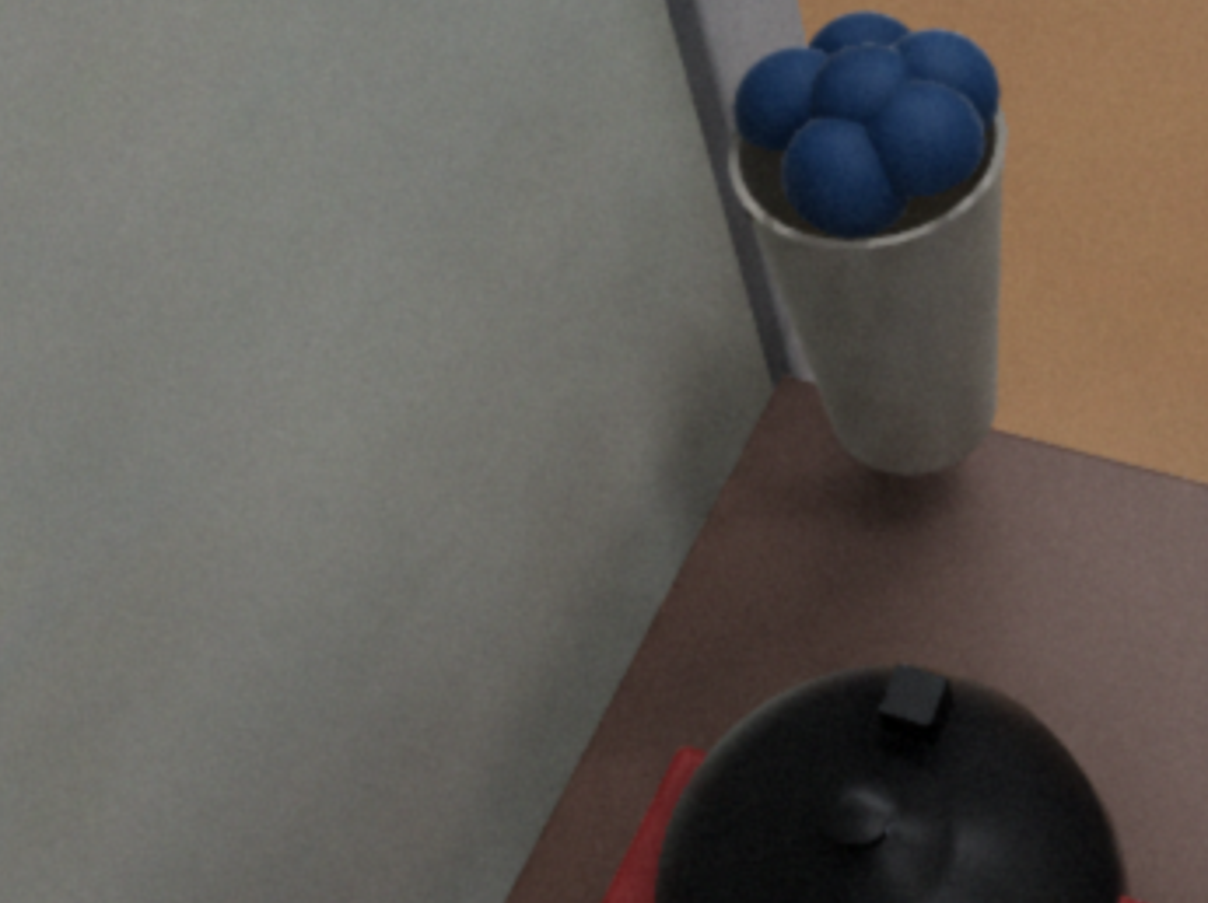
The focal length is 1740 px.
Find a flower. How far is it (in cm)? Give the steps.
Location: (887, 131)
Edge pixels: (781, 170), (979, 47)
Span in the image = √((979 - 781)² + (170 - 47)²) = 233 px
True span ≈ 5.6 cm
Depth = focal length × true span / span in the image = 1740 × 5.6 / 233 = 41.8 cm
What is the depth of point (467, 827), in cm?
47.6
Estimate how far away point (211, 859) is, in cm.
37.4
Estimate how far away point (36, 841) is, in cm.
32.4
